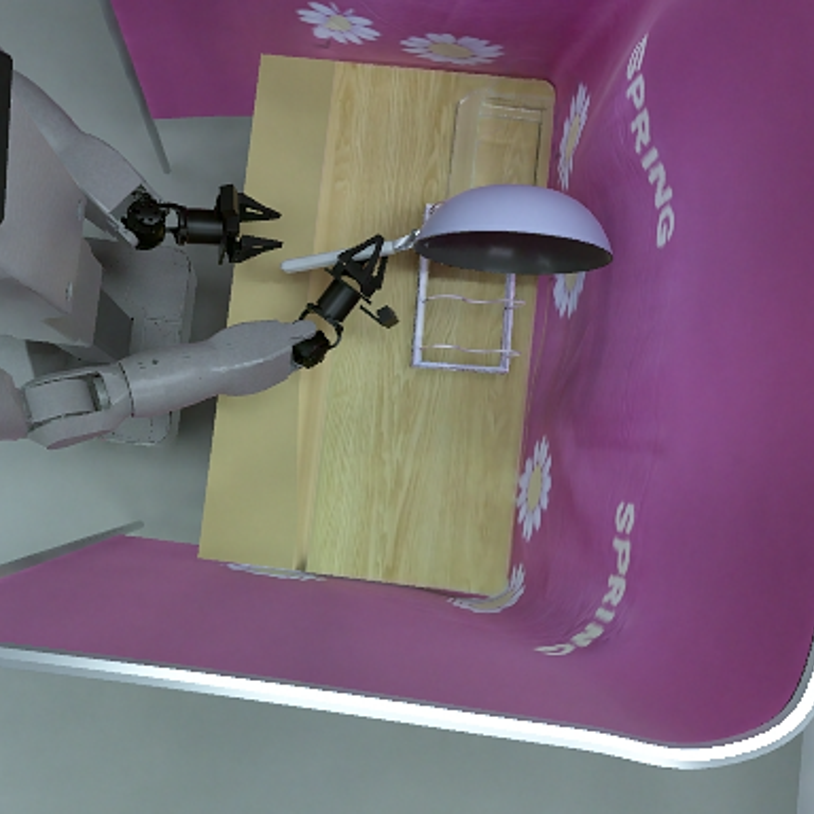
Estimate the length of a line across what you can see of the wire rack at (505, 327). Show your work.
Physical size: about 19.0 cm
Edge pixels: (415, 312), (512, 321)
Size in the image = sqrt((512 - 415)^2 + (321 - 312)^2) = 97 px
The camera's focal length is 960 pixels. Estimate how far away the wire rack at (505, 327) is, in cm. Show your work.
Depth = focal length * physical size / size in the image = 960 * 19.0 / 97 = 188.0 cm
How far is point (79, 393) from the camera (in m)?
1.49
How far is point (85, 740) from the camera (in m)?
2.56
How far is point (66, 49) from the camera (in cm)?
269.7
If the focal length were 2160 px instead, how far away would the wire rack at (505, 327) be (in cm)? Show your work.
Depth = focal length * physical size / size in the image = 2160 * 19.0 / 97 = 423.1 cm
